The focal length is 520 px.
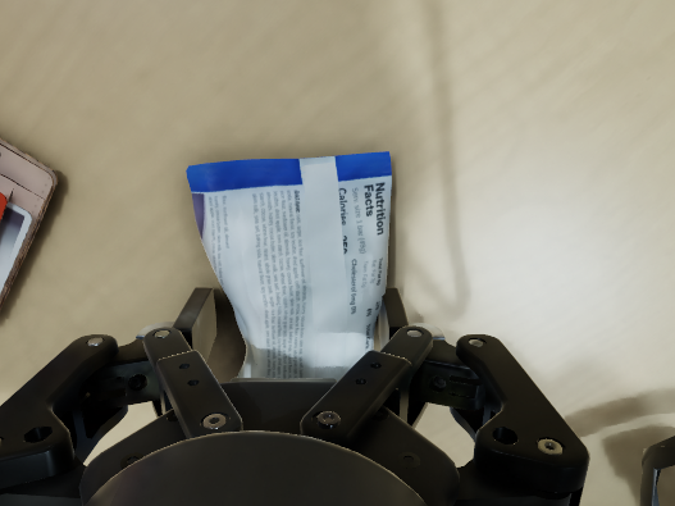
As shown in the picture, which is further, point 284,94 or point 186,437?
point 284,94

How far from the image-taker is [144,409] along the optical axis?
23.0 centimetres

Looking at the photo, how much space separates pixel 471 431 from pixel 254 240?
96mm

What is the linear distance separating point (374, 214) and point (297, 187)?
3.0 cm

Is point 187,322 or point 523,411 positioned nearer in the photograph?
point 523,411

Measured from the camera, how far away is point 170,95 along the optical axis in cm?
18.7

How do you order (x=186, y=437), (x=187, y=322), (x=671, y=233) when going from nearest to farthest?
(x=186, y=437), (x=187, y=322), (x=671, y=233)

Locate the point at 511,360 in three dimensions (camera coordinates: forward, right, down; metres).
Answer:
(0.148, 0.050, 0.031)

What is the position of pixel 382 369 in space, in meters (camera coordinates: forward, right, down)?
(0.136, 0.012, 0.031)

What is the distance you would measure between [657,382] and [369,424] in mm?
169

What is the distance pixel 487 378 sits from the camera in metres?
0.142

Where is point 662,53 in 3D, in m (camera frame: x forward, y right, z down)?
(0.184, 0.113, -0.069)

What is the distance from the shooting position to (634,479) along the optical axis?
0.244 m

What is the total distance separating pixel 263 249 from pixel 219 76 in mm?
63

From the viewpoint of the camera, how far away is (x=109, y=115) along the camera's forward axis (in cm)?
18.9

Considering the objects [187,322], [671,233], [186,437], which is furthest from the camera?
[671,233]

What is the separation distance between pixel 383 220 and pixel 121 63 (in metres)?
0.109

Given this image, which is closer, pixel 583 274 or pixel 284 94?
pixel 284 94

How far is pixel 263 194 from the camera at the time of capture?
0.609 feet

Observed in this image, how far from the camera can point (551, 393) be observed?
0.228 m

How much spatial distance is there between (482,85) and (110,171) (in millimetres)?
141

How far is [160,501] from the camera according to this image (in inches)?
2.75

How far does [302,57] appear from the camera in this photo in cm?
18.3
